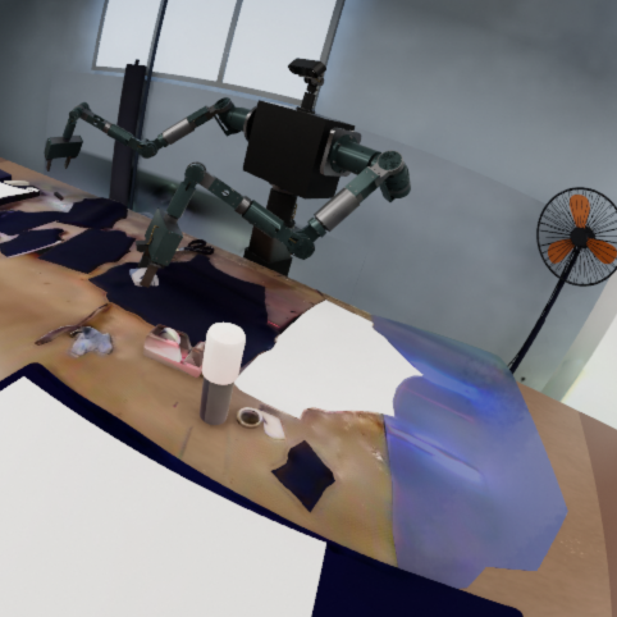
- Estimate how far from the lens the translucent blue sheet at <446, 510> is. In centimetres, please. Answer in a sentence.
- It's about 70.4 cm away.
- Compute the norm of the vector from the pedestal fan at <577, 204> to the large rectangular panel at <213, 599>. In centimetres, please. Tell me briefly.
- Around 201.8 cm, point to point.
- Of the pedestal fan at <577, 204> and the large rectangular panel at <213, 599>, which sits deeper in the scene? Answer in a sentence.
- The pedestal fan sits farther back.
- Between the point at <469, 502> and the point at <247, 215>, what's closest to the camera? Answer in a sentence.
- The point at <469, 502> is closer to the camera.
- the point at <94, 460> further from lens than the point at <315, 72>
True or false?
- False
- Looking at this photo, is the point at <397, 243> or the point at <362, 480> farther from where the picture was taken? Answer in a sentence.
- I think the point at <397, 243>.
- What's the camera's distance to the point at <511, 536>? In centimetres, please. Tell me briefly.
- Approximately 66.7 cm.
